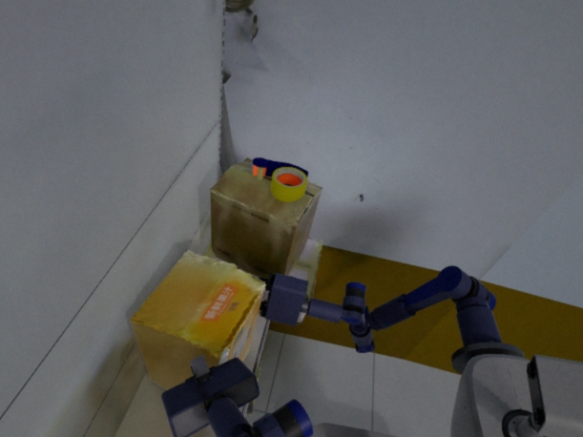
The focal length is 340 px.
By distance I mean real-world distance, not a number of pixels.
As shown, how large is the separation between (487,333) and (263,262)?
0.621m

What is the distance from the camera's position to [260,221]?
2.989 ft

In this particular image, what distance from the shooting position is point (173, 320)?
2.238 feet

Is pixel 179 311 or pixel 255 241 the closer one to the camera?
pixel 179 311

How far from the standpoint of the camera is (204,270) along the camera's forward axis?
0.783 meters

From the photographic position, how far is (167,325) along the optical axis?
67.2 cm

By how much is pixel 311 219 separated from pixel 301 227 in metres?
0.127

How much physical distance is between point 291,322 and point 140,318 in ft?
1.213

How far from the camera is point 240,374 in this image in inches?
23.60

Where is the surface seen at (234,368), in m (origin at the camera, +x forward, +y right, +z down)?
(0.624, -0.106, 0.278)

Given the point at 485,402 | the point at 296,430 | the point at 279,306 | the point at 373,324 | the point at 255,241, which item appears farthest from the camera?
the point at 373,324

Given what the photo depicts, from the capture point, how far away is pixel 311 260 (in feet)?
3.804

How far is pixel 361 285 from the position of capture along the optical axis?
886 millimetres

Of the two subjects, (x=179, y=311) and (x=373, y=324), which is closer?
(x=179, y=311)

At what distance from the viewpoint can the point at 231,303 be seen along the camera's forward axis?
2.415 feet

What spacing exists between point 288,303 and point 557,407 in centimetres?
53.4

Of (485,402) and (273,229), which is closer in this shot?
(485,402)

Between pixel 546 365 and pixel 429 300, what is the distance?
1.528 ft

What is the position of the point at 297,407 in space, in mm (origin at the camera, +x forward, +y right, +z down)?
(471, 8, 267)

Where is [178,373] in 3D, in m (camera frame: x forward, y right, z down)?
(0.783, -0.261, 0.359)

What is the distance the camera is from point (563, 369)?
514 mm

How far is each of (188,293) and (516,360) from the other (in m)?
0.736

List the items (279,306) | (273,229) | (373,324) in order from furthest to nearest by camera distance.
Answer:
(373,324) → (273,229) → (279,306)
